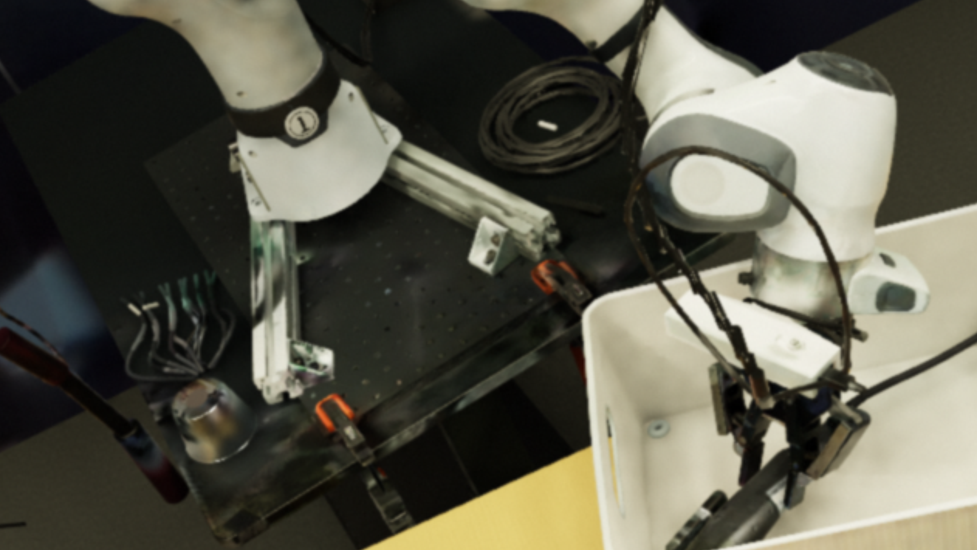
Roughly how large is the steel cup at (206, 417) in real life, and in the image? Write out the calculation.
Physical span ≈ 8.5 cm
Endpoints: (179, 390), (239, 450)
Span in the image = √((239 - 179)² + (450 - 390)²) = 85 px
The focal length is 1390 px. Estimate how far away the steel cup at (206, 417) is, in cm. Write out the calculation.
Depth = focal length · physical span / span in the image = 1390 · 8.5 / 85 = 139.0 cm
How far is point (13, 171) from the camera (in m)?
2.388
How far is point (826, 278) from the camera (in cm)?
100.7
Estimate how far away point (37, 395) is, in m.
2.708
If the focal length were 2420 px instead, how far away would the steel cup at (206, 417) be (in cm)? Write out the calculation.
Depth = focal length · physical span / span in the image = 2420 · 8.5 / 85 = 242.0 cm
